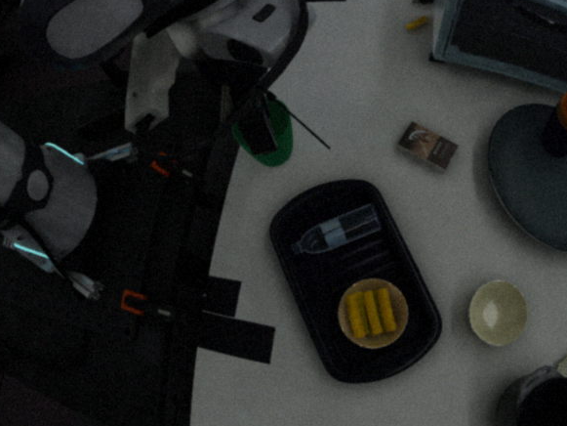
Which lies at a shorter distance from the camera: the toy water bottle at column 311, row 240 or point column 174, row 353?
toy water bottle at column 311, row 240

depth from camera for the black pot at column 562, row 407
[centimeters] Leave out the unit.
29.6

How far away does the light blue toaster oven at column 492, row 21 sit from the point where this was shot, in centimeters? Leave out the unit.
38.1

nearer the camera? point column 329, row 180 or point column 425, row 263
point column 425, row 263

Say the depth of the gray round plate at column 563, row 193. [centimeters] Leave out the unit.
40.3

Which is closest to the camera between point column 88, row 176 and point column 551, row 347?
point column 551, row 347

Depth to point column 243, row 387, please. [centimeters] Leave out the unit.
41.7

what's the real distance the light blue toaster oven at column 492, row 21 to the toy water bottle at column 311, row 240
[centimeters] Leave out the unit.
40.7

